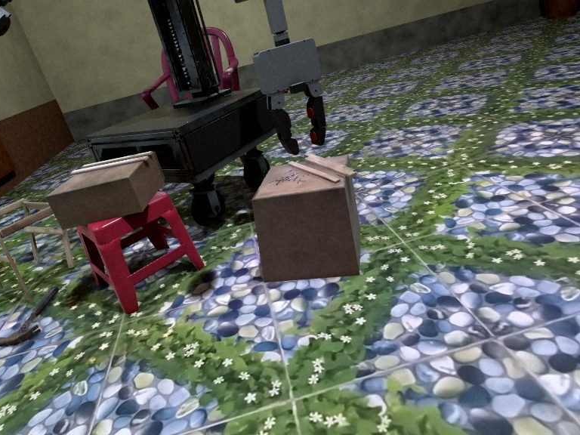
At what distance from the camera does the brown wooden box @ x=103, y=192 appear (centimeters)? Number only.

104.5

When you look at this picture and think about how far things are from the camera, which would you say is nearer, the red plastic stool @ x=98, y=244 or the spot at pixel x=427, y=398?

spot at pixel x=427, y=398

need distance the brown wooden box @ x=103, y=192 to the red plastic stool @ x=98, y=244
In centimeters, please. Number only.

13.8

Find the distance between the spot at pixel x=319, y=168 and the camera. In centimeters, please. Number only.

111.1

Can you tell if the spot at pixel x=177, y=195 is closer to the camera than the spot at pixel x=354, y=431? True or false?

False.

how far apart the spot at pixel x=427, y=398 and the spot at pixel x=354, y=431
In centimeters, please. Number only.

13.9

